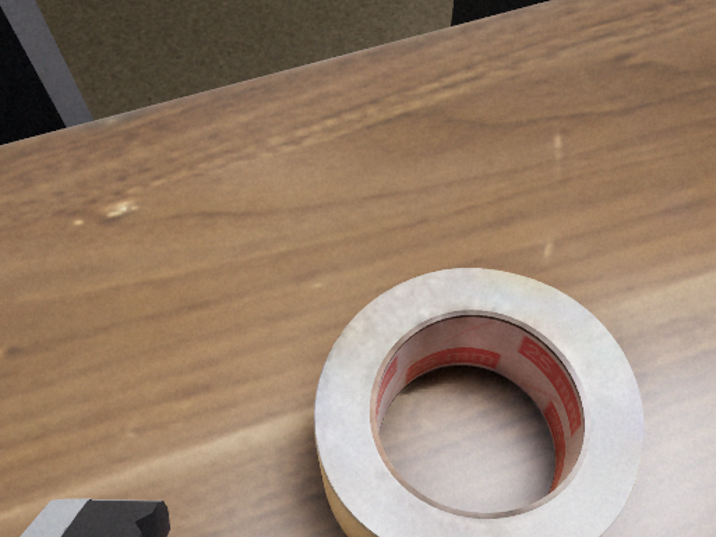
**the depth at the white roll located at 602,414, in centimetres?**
about 14.5cm

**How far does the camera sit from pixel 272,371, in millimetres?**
about 182mm

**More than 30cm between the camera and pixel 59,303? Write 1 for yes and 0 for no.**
0

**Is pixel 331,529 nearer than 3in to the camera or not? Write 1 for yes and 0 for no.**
0

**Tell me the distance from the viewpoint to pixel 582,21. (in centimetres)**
about 24.3cm

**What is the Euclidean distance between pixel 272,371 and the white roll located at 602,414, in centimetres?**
about 8.0cm

